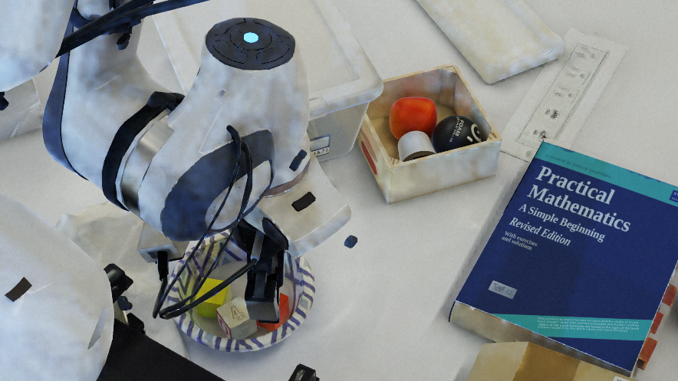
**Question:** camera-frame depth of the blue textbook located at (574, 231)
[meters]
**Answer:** 1.13

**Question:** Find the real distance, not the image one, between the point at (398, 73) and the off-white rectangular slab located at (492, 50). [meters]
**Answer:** 0.12

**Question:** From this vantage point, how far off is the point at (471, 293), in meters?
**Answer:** 1.08

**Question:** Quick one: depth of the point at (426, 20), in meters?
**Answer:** 1.41

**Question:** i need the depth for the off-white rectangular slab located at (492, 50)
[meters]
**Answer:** 1.34

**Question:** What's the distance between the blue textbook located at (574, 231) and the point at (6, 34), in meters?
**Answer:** 0.79

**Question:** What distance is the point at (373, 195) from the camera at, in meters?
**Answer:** 1.22

